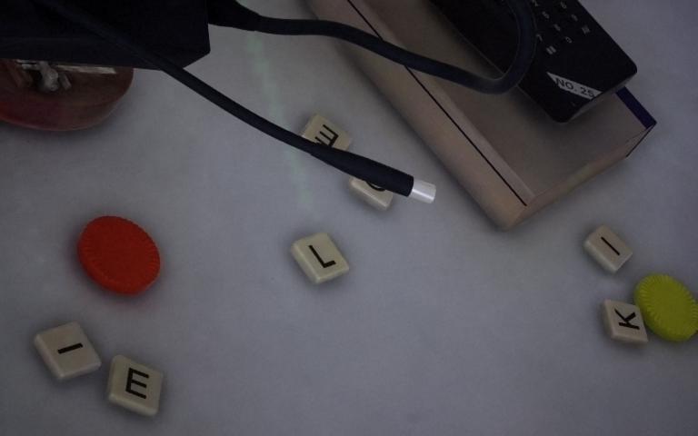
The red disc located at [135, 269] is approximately 32 mm in width.
